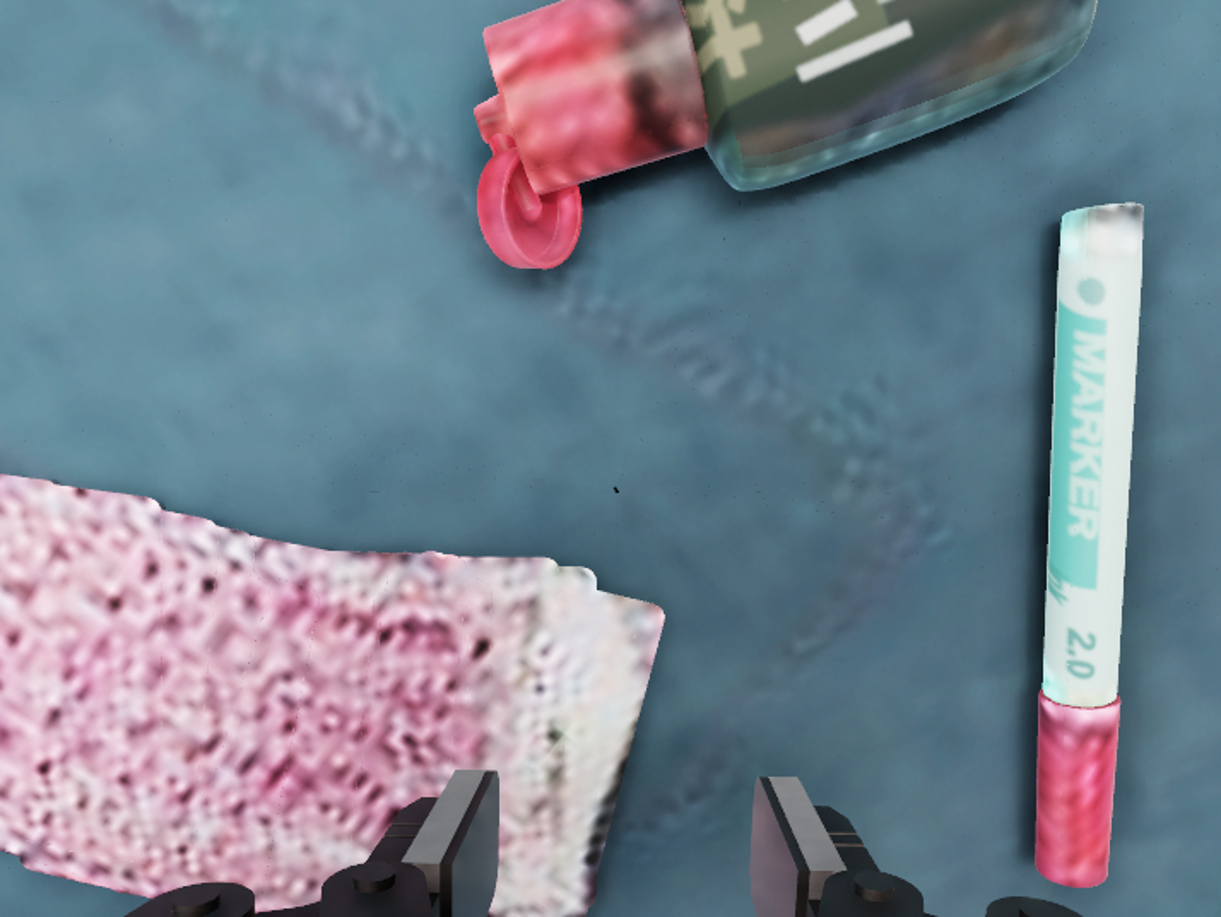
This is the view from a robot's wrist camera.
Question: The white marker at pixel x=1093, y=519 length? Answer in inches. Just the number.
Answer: 4.0

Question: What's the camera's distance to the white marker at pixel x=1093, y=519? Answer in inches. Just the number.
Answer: 7.3

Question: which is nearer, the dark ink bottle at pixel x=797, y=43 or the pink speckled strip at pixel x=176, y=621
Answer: dark ink bottle

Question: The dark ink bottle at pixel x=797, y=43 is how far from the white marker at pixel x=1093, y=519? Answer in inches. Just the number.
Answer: 4.3

